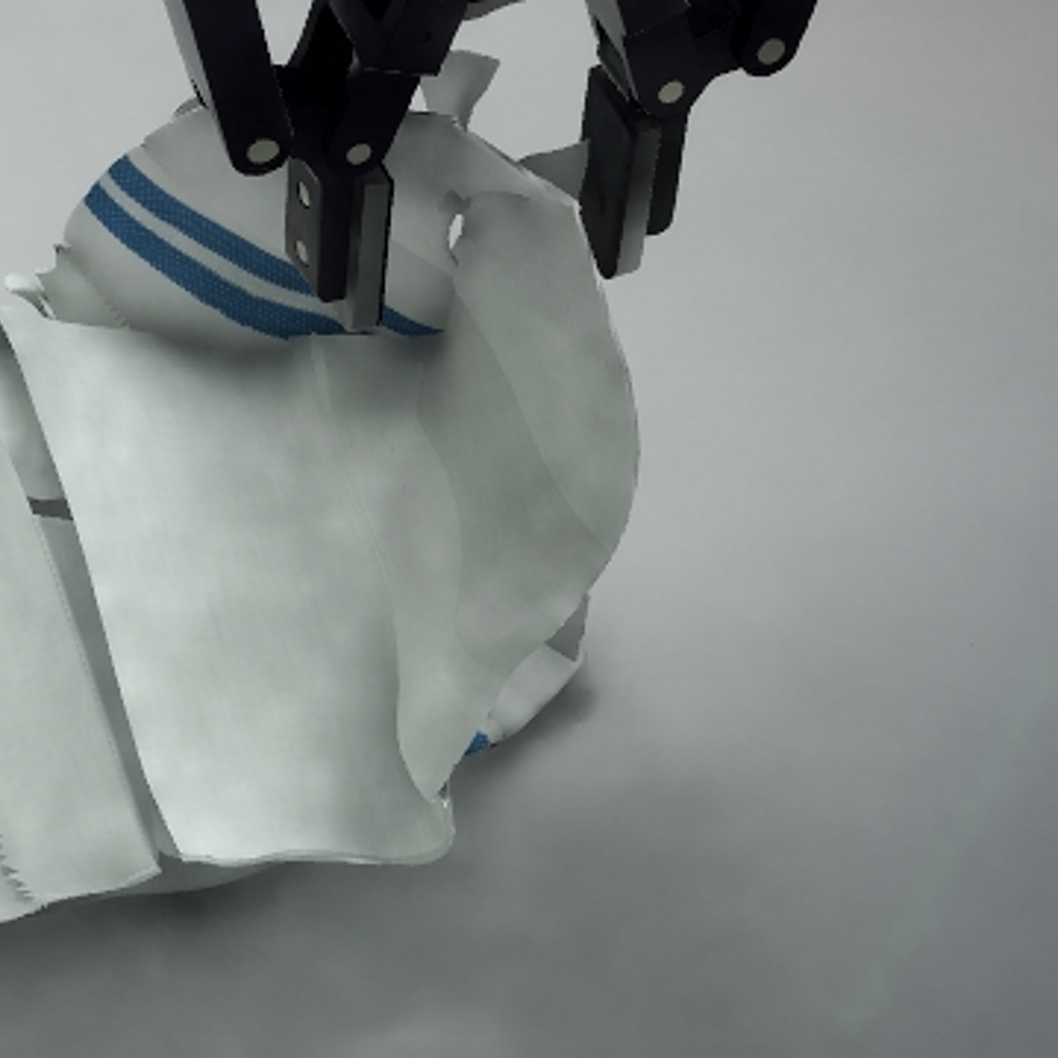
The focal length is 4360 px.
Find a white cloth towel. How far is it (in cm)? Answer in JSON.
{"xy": [101, 592], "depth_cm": 85.2}
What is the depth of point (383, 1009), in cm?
86.4
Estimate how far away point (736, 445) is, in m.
0.99
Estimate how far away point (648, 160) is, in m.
0.80
